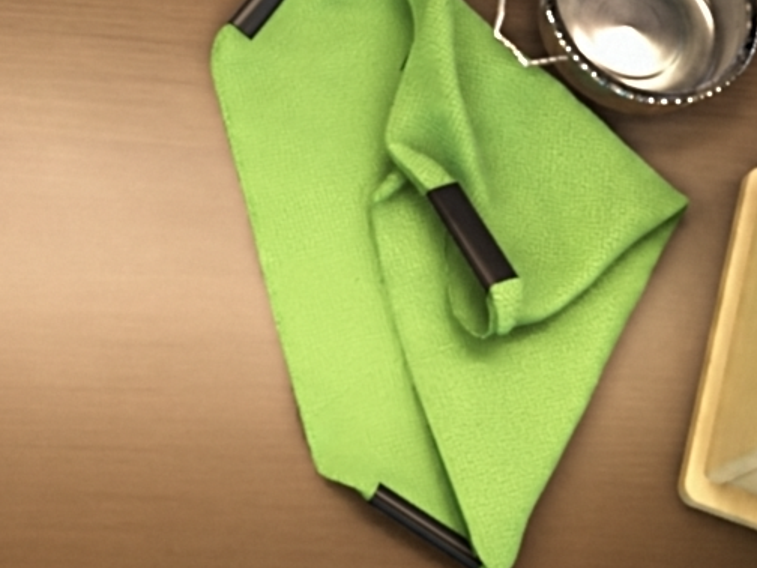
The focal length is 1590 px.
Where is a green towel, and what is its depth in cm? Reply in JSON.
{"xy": [427, 137], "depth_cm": 64.9}
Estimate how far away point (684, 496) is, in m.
0.63
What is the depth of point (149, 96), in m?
0.65
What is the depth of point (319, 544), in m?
0.59
